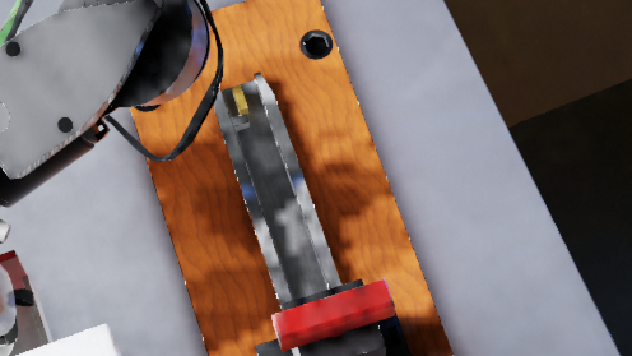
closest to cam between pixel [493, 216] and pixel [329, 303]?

pixel [329, 303]

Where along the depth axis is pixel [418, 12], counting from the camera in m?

0.965

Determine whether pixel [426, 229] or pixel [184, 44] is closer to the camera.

pixel [184, 44]

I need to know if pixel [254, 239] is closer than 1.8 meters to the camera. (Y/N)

Y

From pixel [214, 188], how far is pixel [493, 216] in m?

0.153

